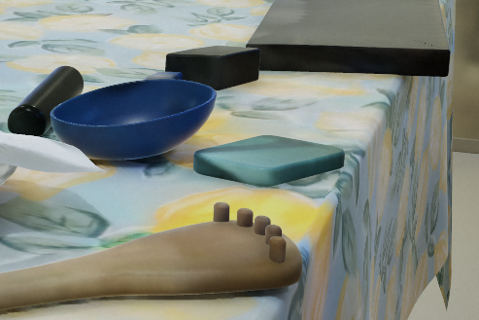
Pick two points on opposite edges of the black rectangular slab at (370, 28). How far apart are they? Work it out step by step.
Real span ≈ 14.8 cm
Edge pixels: (258, 25), (445, 31)
Apparent span = √((445 - 258)² + (31 - 25)²) = 187 px
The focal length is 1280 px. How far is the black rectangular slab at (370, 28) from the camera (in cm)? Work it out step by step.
Depth = focal length × real span / apparent span = 1280 × 14.8 / 187 = 101.3 cm
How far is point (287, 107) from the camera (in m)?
0.844
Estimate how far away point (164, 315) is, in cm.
50.8
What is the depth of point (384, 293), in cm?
96.6
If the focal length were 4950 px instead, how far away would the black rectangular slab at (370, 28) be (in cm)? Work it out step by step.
Depth = focal length × real span / apparent span = 4950 × 14.8 / 187 = 391.8 cm
